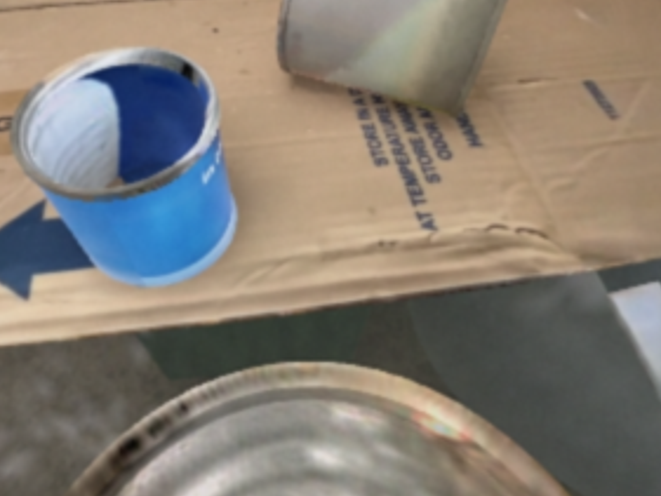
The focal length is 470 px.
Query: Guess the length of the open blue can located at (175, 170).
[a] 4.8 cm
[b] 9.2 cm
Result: b
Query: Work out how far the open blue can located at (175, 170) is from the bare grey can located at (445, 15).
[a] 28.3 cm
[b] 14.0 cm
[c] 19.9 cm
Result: b
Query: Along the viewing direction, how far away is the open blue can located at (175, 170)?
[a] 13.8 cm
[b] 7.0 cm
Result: a
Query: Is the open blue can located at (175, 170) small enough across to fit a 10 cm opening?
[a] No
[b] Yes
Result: b
